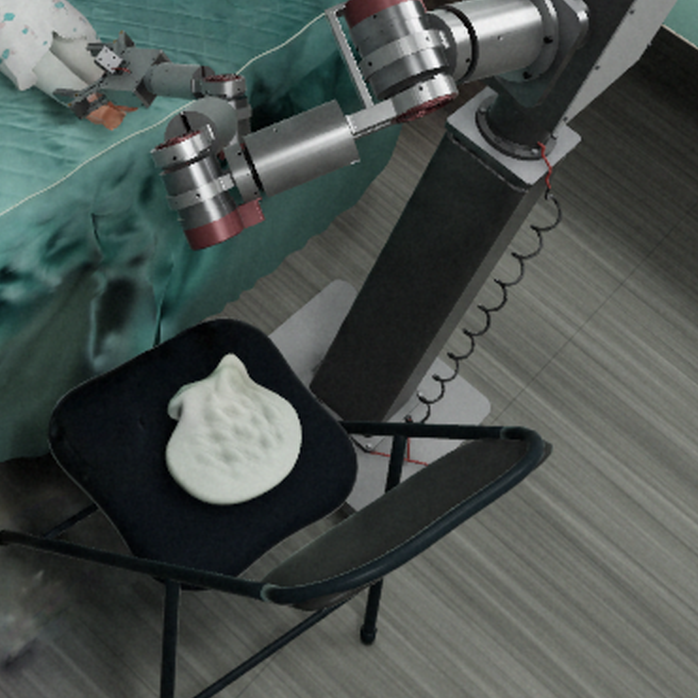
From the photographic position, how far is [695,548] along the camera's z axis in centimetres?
299.1

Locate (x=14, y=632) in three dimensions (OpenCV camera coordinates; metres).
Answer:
(-0.562, 0.475, 2.416)

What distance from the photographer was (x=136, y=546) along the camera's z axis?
2139 millimetres

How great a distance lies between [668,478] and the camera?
3.073 meters

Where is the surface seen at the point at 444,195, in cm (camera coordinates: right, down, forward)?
(15.4, -25.0, 232.5)

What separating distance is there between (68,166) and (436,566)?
42.30 inches

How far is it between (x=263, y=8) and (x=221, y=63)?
17.3cm

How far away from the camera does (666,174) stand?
11.935 feet

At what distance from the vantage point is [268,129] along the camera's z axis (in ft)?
5.679

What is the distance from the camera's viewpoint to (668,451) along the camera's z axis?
10.217 ft

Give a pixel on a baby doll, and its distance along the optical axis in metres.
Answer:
[29, 19], 2.208 metres

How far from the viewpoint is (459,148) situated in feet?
7.384

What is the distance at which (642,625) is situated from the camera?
2843 millimetres

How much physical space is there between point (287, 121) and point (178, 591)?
71.9 cm

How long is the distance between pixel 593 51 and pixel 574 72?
47mm

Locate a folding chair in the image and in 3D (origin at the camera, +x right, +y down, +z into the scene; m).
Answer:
[123, 432], at (-0.351, 0.130, 2.224)
